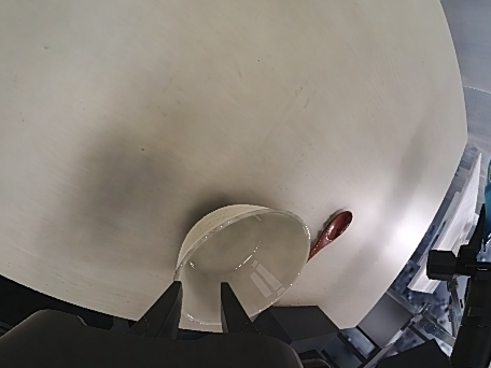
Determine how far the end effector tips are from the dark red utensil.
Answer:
23.4 cm
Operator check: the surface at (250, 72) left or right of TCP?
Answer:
right
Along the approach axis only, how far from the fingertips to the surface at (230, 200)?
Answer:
10.5 cm
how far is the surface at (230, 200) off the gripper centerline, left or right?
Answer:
2.0 cm to the right
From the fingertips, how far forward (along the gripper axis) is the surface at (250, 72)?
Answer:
10.5 cm
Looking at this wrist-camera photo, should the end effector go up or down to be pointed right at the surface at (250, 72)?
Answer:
up
